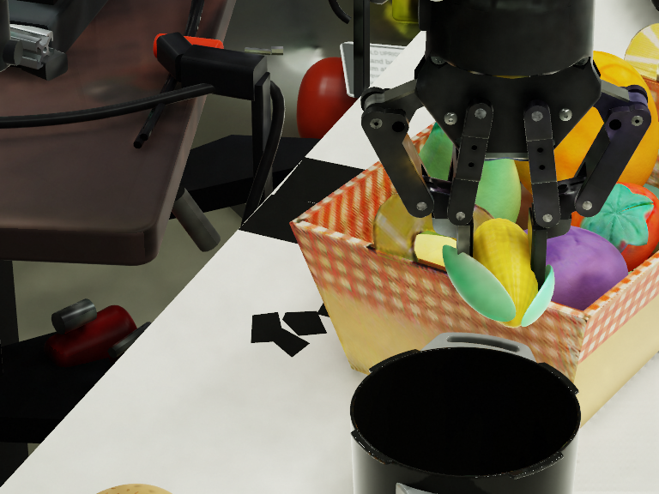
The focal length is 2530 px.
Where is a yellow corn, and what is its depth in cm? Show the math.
Location: (483, 275)
Edge pixels: (466, 301), (529, 252)
Span in pixels = √((529 − 466)² + (301 − 252)²) = 80 px
Real span ≈ 3.9 cm
Distance = focal length × real span ÷ span in pixels = 2530 × 3.9 ÷ 80 = 123.3 cm
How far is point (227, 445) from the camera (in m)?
1.344
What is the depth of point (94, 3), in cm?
173.5
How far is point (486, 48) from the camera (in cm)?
110.3
